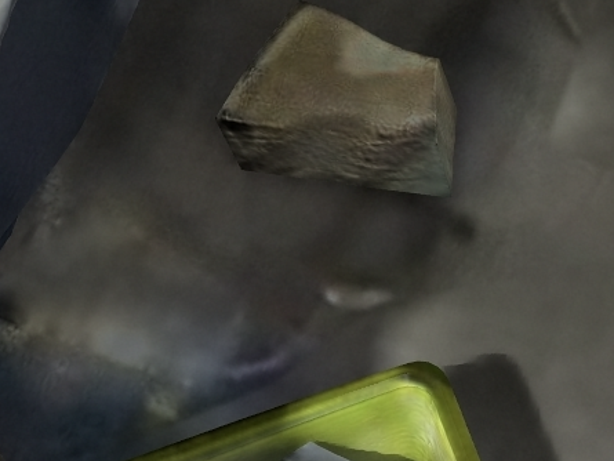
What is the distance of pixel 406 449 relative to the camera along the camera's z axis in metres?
0.69

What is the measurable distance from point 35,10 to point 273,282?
1.545 ft

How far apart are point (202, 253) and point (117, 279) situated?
0.06 meters

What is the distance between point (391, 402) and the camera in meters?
0.65

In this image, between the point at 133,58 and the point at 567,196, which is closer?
the point at 567,196

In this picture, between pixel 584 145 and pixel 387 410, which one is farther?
pixel 584 145

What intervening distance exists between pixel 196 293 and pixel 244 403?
81mm

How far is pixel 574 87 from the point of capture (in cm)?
87.0

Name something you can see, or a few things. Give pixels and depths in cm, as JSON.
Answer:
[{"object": "block", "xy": [369, 124], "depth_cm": 80.1}]

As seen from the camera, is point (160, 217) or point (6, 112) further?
point (160, 217)

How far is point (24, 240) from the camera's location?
0.89 m

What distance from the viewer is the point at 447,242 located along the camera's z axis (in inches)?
33.08

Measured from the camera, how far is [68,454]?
32.38 inches

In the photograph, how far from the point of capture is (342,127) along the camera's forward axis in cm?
80.6

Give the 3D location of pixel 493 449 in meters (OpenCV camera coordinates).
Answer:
(0.104, 0.123, 0.782)

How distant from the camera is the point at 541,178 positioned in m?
0.85

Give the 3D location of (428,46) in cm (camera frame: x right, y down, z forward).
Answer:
(7.9, -12.1, 90.2)

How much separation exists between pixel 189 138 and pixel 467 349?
235 millimetres
